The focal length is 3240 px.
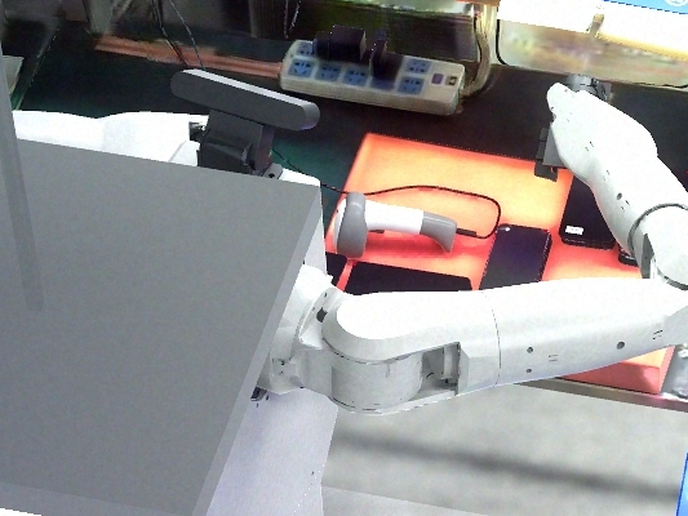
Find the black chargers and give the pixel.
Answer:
[329, 45]

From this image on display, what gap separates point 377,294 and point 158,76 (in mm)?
1208

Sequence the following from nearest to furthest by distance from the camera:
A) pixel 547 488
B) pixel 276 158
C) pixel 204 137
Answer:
pixel 204 137 → pixel 276 158 → pixel 547 488

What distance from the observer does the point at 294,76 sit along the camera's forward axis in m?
4.85

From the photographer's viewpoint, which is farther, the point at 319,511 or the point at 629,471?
the point at 629,471

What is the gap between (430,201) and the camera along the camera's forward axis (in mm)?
4618

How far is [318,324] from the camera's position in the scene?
377.9 centimetres

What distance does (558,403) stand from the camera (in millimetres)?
5424

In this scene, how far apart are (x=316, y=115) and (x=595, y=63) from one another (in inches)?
90.10

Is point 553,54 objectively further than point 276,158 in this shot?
Yes

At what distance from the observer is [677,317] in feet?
12.60

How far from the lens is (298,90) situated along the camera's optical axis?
4.86 metres

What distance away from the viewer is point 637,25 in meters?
4.34

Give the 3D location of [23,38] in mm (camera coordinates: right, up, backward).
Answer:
(-492, 338, -4986)

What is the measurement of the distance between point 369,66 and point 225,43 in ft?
0.85

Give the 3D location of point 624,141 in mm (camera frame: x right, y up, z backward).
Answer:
(355, 148, -4110)

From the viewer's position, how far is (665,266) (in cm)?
388.7

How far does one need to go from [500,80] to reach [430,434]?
77.2 centimetres

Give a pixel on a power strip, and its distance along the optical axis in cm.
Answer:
(444,78), 482.9 cm
